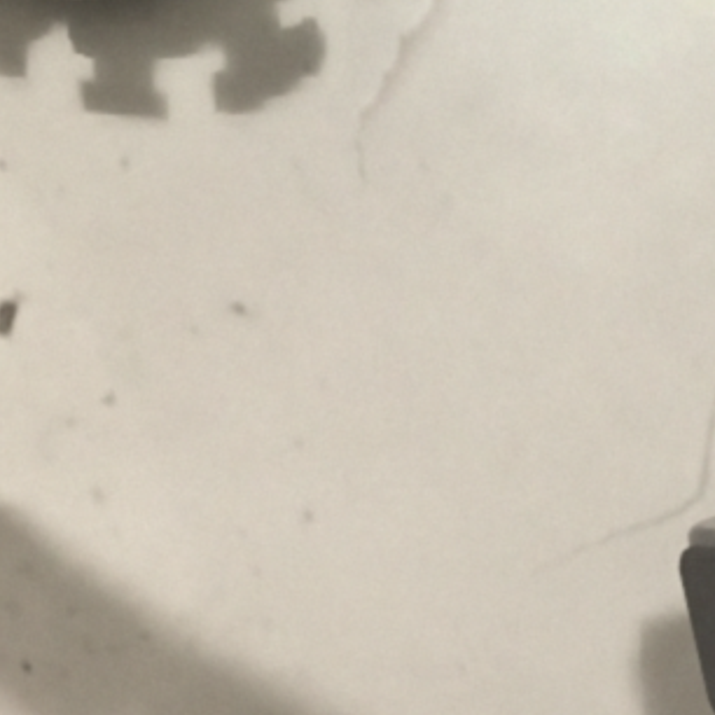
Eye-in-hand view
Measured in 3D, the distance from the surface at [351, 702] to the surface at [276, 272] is 8.3cm.
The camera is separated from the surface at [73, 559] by 22.1cm.
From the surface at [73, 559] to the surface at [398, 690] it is 6.6cm.
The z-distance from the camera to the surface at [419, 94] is 21.5cm.
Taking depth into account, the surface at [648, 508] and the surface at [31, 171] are 13.0cm apart.
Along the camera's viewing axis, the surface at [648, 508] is 22.9cm out.
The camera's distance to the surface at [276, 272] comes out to 21.7cm.
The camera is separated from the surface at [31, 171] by 21.1cm.
